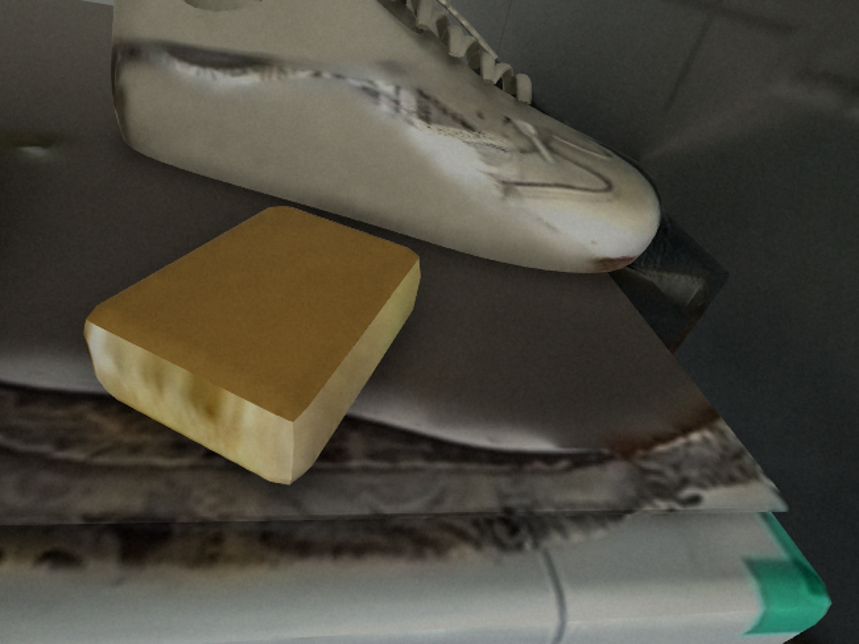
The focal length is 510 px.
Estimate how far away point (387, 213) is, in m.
0.205
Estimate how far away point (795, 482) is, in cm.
20.1
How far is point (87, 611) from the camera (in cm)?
9.0
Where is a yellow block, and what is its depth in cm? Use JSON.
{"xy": [182, 353], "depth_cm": 10.2}
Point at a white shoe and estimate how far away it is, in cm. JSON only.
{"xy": [492, 165], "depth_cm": 19.2}
